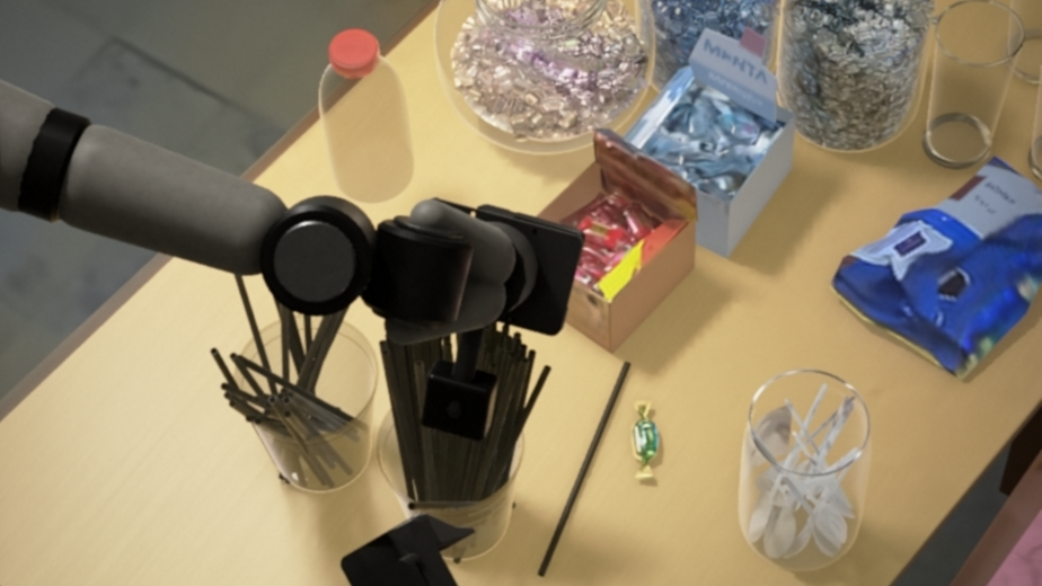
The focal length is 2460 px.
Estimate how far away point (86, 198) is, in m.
1.386
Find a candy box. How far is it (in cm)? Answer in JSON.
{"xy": [628, 290], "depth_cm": 192.5}
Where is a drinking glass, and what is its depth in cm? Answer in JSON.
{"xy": [967, 107], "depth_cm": 197.8}
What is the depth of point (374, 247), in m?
1.409
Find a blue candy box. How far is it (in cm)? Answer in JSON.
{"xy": [711, 68], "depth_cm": 199.8}
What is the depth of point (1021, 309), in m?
1.955
